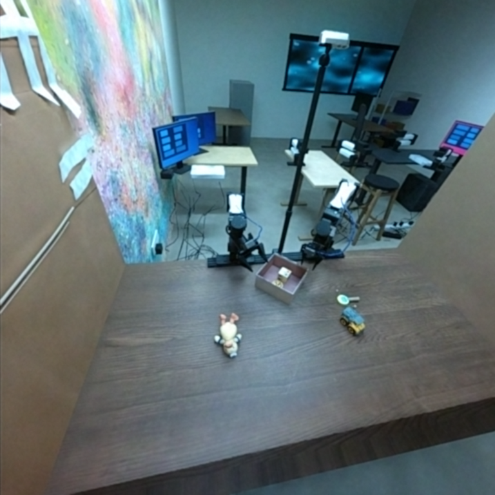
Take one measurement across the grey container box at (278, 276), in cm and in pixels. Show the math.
Physical span ≈ 20.0 cm
Opposite edges: (262, 267), (299, 288)
Apparent span = √((299 − 262)² + (288 − 267)²) = 43 px
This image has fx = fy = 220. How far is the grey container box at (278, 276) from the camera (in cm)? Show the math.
Depth = focal length × physical span ÷ apparent span = 220 × 20.0 ÷ 43 = 102.3 cm
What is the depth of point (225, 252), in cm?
235.1
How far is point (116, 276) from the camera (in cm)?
100.1
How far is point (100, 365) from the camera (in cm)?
76.1
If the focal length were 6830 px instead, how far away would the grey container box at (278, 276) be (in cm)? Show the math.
Depth = focal length × physical span ÷ apparent span = 6830 × 20.0 ÷ 43 = 3176.7 cm
